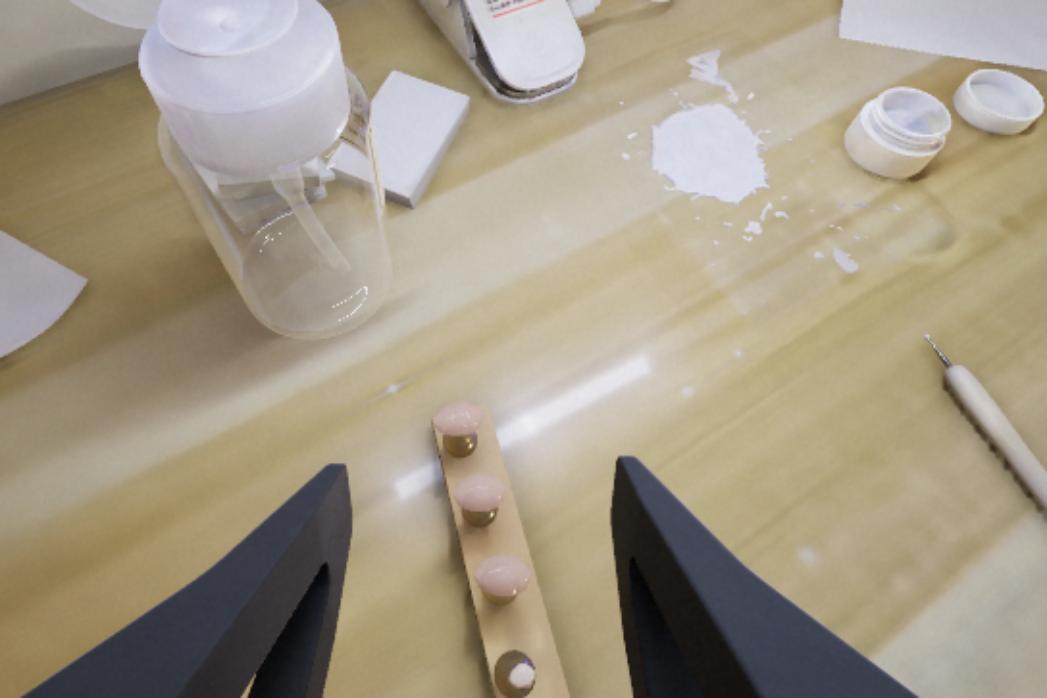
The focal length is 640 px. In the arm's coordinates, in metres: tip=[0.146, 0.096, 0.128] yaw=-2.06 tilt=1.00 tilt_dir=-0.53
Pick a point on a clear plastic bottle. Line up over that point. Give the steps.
Clear plastic bottle: at (245, 154)
Going straight down, the gripper lands at: (468, 562)
Error right in the image ≈ -0.057 m
Error up in the image ≈ 0.077 m
Image right, in the arm's axes = (cos(yaw), sin(yaw)) = (cos(-2.06), sin(-2.06)) = (-0.470, -0.883)
Image up, in the arm's axes = (-sin(yaw), cos(yaw)) = (0.883, -0.470)
Move = error right × image right + error up × image up = -0.057 × (-0.470, -0.883) + 0.077 × (0.883, -0.470) = (0.095, 0.014) m
New position = tip + move = (0.146, 0.096) + (0.095, 0.014) = (0.241, 0.110) m
Distance to move = √(0.095² + 0.014²) = 0.096 m
Already lined up (within 0.02 m)? 0.096 ≥ 0.02, so no
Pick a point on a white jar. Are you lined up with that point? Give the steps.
White jar: at (888, 127)
Going straight down, the gripper lands at: (468, 562)
Error right in the image ≈ 0.169 m
Error up in the image ≈ 0.167 m
Image right, in the arm's axes = (cos(yaw), sin(yaw)) = (cos(-2.06), sin(-2.06)) = (-0.470, -0.883)
Image up, in the arm's axes = (-sin(yaw), cos(yaw)) = (0.883, -0.470)
Move = error right × image right + error up × image up = 0.169 × (-0.470, -0.883) + 0.167 × (0.883, -0.470) = (0.068, -0.228) m
New position = tip + move = (0.146, 0.096) + (0.068, -0.228) = (0.214, -0.132) m
Distance to move = √(0.068² + (-0.228)²) = 0.238 m
Lined up (within 0.02 m)? 0.238 ≥ 0.02, so no
